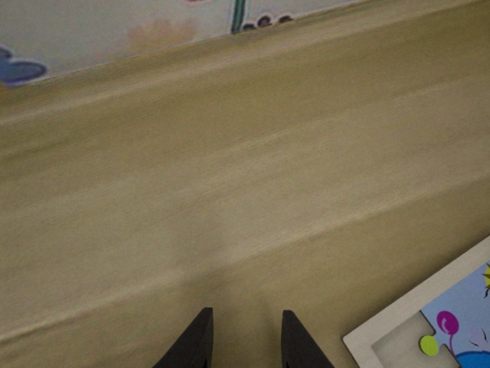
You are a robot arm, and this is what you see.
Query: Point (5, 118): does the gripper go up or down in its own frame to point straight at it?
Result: up
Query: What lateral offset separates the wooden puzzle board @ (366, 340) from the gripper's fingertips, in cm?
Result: right by 5.7 centimeters
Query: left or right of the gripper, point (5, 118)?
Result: left
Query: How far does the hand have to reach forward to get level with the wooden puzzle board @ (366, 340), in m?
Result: 0.033 meters
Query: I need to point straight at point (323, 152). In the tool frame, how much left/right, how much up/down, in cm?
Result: right by 4.6 centimeters, up by 3.1 centimeters
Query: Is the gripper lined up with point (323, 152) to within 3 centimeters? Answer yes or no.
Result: no
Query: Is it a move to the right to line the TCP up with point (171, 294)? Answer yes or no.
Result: no
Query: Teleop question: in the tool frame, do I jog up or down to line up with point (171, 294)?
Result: down
